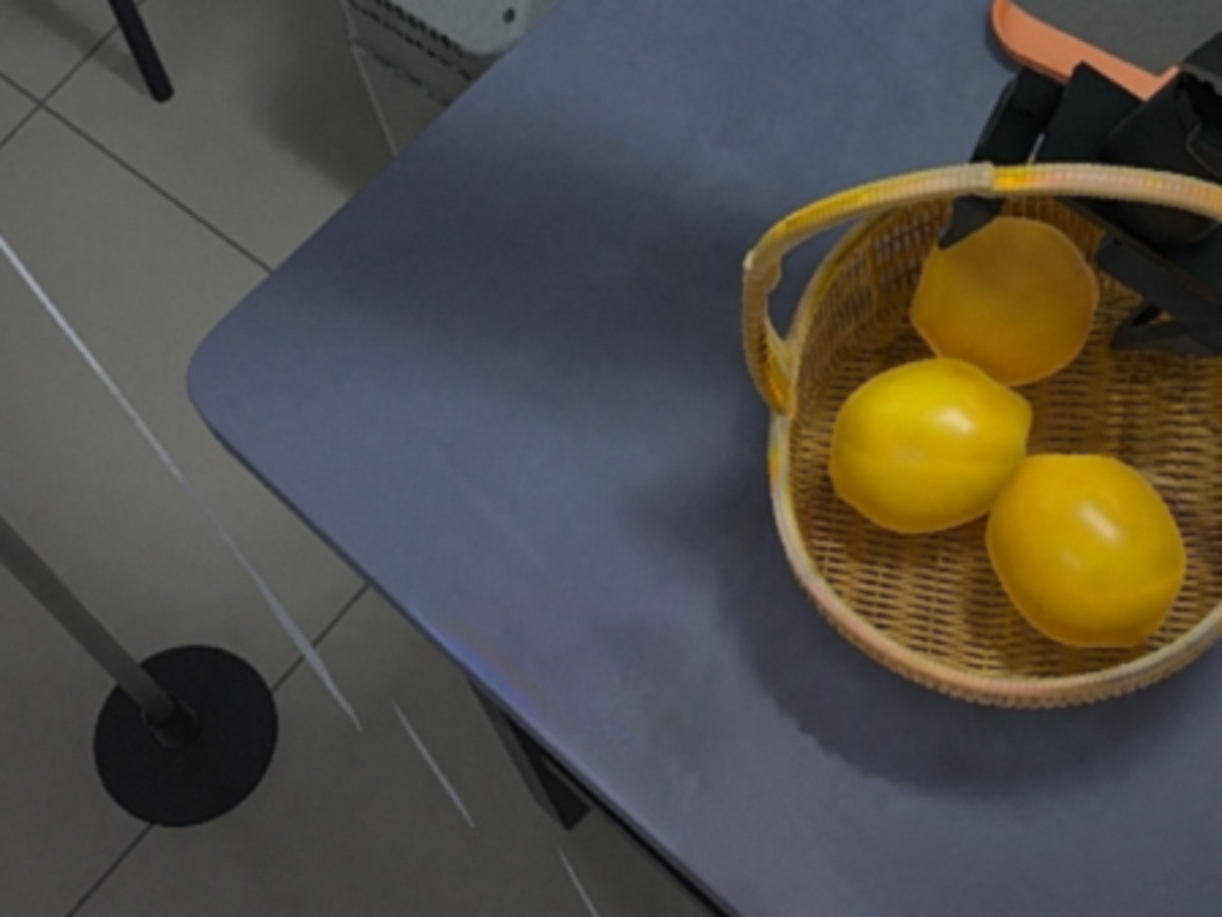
The yellow citrus fruit at 1119,580 is roughly 0.081 m across.
The distance between the lens and the yellow citrus fruit at 1119,580 is 0.969 m.
